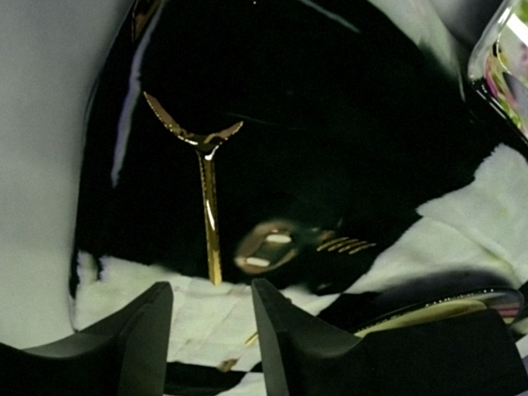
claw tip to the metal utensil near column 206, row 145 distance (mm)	55
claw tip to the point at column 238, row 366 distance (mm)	187
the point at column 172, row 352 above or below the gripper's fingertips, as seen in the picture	below
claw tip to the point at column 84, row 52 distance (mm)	99
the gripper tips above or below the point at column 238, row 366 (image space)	above
